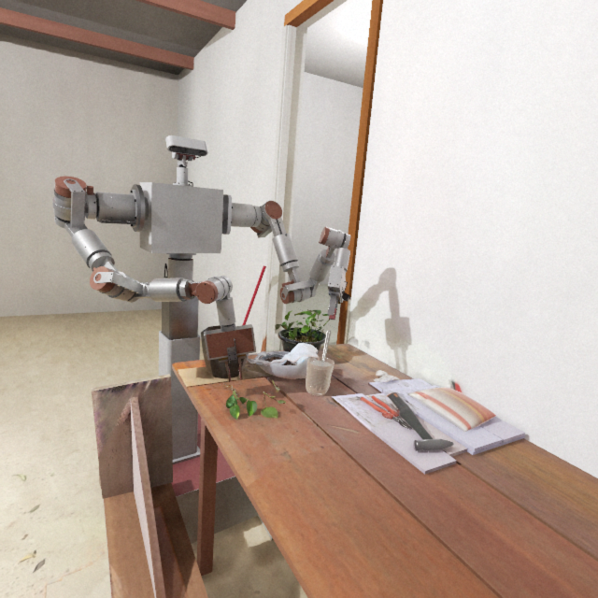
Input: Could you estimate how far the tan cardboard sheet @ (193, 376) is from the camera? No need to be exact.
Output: about 1.4 m
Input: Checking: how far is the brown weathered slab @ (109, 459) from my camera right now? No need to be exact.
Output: about 1.3 m
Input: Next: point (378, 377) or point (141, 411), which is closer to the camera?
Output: point (141, 411)
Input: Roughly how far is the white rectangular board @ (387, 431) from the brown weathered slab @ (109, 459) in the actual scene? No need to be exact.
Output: about 0.9 m
